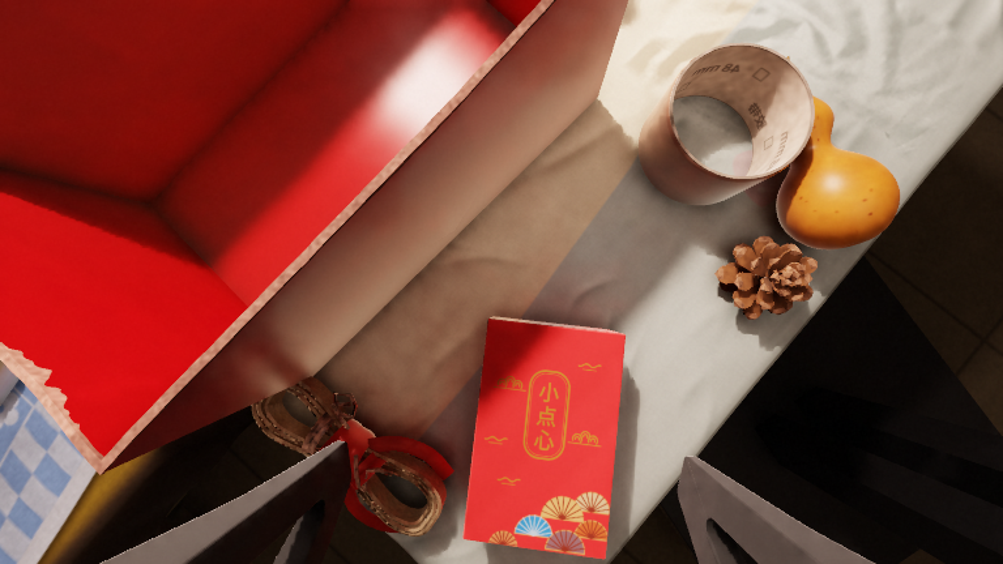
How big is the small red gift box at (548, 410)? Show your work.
Real size ≈ 12.1 cm
Edges: (533, 549), (559, 323)
Size in pixels = √((559 − 533)² + (549 − 323)²) = 227 px
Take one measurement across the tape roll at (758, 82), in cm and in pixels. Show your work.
Real size ≈ 7.8 cm
Edges: (692, 60), (754, 185)
Size in pixels = √((754 − 692)² + (185 − 60)²) = 140 px
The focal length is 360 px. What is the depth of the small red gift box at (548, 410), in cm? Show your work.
Depth = focal length × real size ÷ size in pixels = 360 × 12.1 ÷ 227 = 19.2 cm
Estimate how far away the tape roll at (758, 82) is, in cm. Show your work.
Depth = focal length × real size ÷ size in pixels = 360 × 7.8 ÷ 140 = 20.1 cm
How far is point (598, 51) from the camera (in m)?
0.190
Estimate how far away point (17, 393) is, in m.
0.262
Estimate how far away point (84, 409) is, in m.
0.121
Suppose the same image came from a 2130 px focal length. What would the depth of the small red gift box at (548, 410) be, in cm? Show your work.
Depth = focal length × real size ÷ size in pixels = 2130 × 12.1 ÷ 227 = 113.5 cm
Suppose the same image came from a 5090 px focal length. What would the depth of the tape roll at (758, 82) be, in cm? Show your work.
Depth = focal length × real size ÷ size in pixels = 5090 × 7.8 ÷ 140 = 283.6 cm
